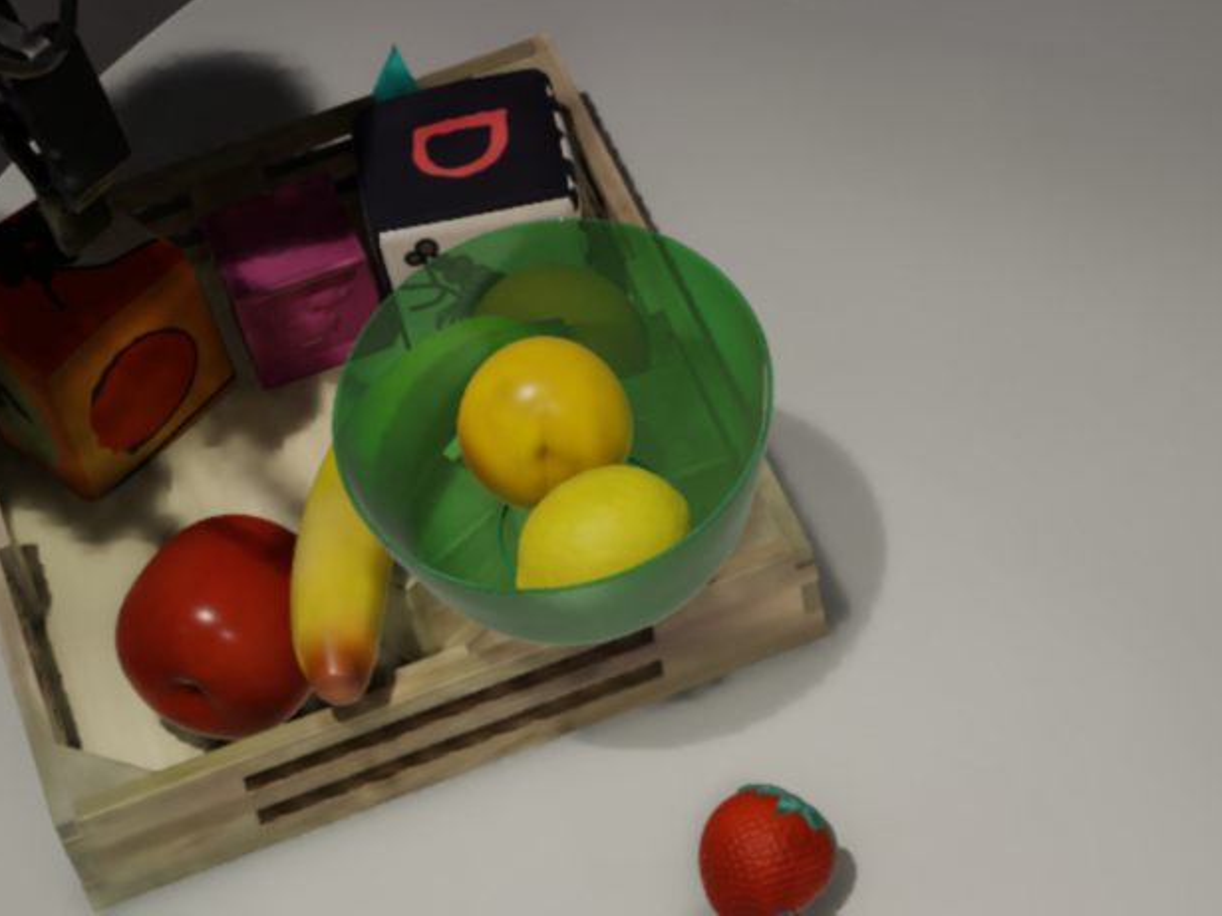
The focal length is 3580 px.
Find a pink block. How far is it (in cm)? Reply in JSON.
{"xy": [305, 291], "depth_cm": 139.4}
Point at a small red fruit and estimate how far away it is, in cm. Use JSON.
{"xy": [769, 823], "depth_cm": 120.8}
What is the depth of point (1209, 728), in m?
1.26
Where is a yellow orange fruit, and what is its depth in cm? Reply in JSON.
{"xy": [509, 424], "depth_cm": 124.2}
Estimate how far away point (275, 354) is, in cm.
141.2
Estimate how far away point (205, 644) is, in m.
1.25
